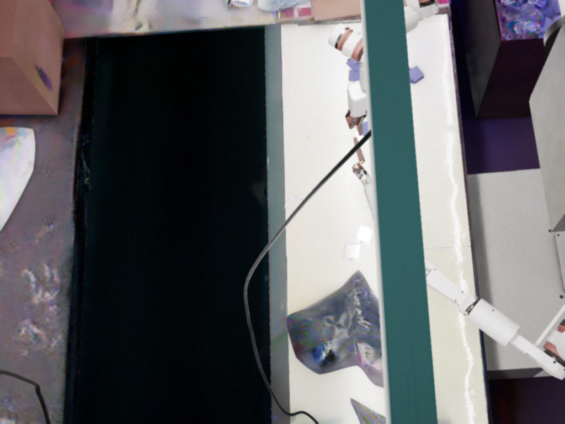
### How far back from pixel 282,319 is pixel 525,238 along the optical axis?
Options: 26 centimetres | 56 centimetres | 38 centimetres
38 centimetres

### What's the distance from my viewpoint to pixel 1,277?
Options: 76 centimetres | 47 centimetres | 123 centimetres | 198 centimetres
198 centimetres

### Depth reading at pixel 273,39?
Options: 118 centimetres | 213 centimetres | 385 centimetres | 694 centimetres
213 centimetres

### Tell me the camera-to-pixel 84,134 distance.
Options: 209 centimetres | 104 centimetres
209 centimetres

